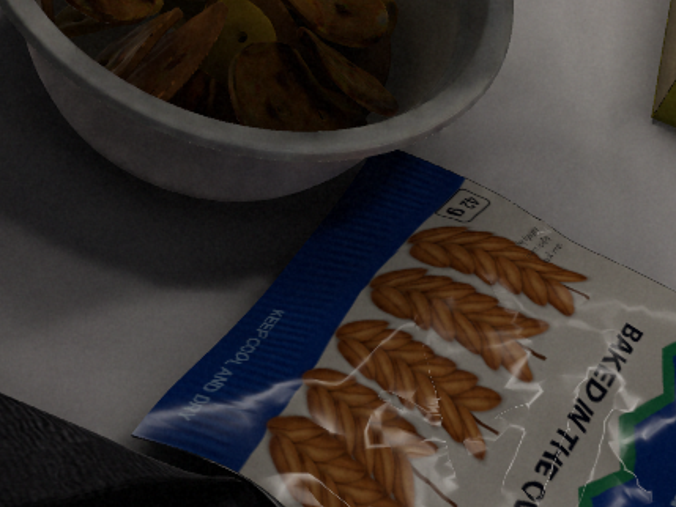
### For the log: distance between the point at (46, 484) and the point at (222, 410) in millimeters? Tell me briefly.
About 57mm, straight-line.

### how far away is the point at (170, 303) from the camera in this shot
Answer in millimeters. Tell me briefly.
The depth is 513mm.

### What's the depth to the point at (326, 462) in millimeters? Tell me briefly.
The depth is 466mm.

### Please report the distance between the lens and the point at (222, 410). Answer in millimeters. Tell me briefly.
Roughly 469mm from the viewpoint.

